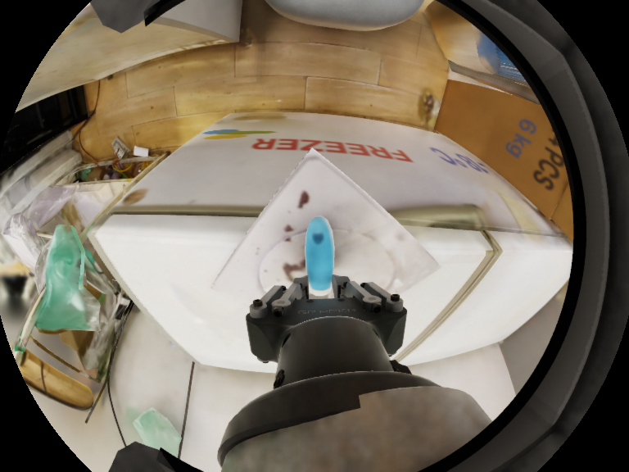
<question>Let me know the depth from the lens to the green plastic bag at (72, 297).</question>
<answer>Approx. 13.0 in</answer>
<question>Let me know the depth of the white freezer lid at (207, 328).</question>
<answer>Approx. 14.0 in</answer>
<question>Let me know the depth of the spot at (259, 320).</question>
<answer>Approx. 4.4 in</answer>
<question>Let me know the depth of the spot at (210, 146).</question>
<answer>Approx. 17.5 in</answer>
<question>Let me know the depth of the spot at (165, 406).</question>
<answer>Approx. 17.5 in</answer>
